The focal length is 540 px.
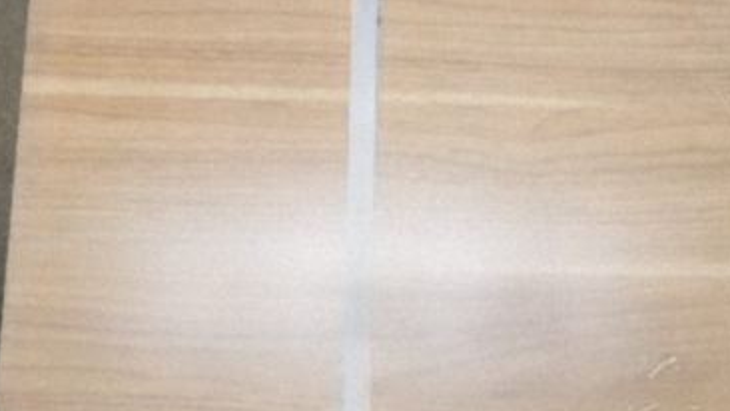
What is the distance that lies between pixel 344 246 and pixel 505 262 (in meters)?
0.102

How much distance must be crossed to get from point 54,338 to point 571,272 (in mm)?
323

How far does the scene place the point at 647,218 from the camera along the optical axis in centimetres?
32.4

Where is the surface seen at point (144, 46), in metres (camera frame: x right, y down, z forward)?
(-0.138, -0.103, 0.362)

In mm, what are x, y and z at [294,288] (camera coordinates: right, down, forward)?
(-41, 51, 346)

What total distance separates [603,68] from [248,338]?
0.282 meters

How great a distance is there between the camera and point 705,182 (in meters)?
0.320

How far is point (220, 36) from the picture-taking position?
357mm

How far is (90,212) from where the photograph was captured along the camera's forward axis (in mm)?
361

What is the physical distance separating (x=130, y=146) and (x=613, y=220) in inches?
12.18

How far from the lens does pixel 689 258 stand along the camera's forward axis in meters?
0.320

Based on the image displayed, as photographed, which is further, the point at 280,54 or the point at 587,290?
the point at 280,54

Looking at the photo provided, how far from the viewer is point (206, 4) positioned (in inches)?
14.13

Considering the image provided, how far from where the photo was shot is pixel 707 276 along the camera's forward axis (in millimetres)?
318

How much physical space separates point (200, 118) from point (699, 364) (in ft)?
1.144

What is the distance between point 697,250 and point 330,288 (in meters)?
0.232

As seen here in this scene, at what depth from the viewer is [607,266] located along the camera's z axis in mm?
325

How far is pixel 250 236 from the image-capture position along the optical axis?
350 millimetres

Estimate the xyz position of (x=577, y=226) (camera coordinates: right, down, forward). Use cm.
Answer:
(13.6, 1.3, 32.8)
